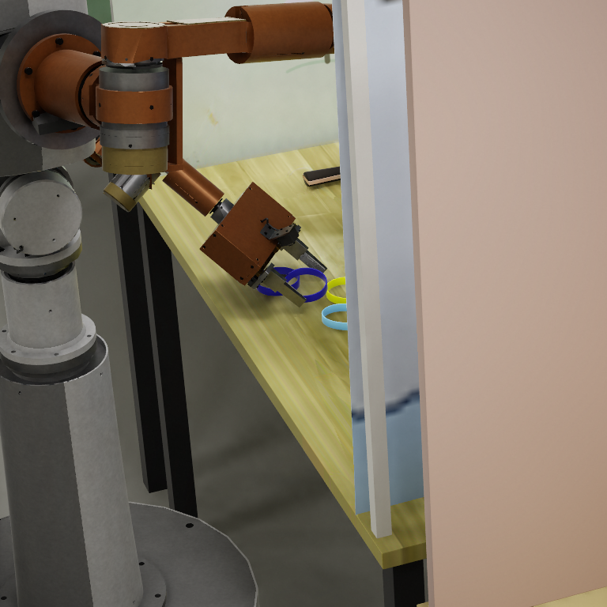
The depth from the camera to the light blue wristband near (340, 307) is 332 centimetres.
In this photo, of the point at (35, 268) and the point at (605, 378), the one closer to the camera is the point at (605, 378).
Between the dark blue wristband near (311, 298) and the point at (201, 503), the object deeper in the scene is the point at (201, 503).
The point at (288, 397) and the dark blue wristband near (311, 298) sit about 24 centimetres from each other.
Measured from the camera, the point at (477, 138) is 239 centimetres away.
